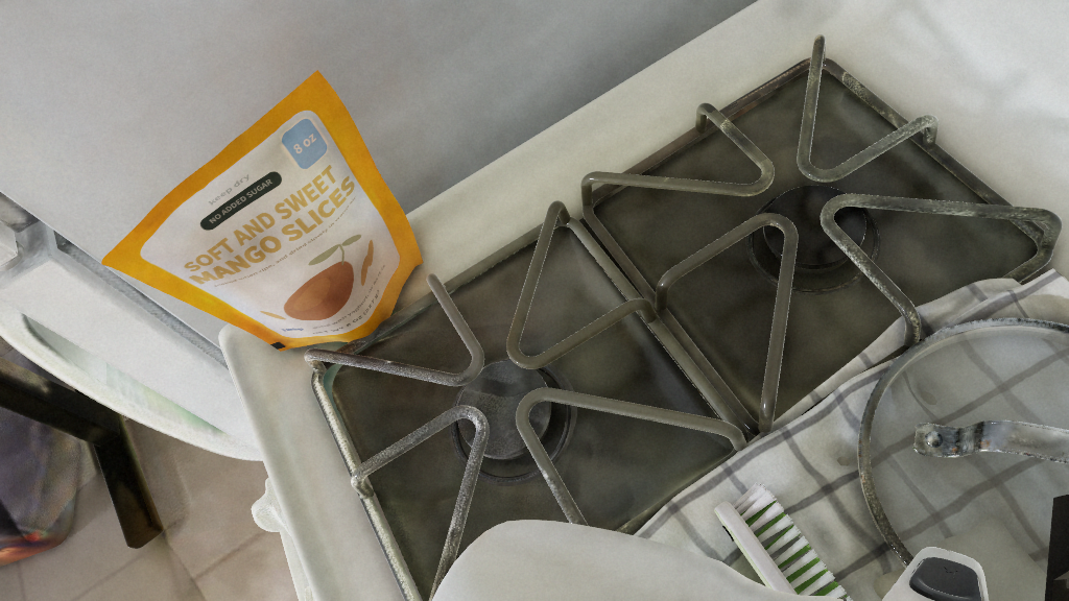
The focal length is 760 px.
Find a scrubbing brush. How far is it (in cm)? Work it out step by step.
Position in the image: (752, 525)
Endpoints: (758, 573), (804, 538)
Size in the image = √((804 - 758)² + (573 - 538)²) = 58 px
Physical size ≈ 2.9 cm
Distance = focal length × physical size / size in the image = 760 × 2.9 / 58 = 38.0 cm
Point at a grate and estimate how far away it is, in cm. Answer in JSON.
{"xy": [634, 303], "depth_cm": 46.6}
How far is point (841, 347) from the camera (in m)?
0.47
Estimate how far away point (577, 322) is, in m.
0.53
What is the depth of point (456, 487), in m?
0.49
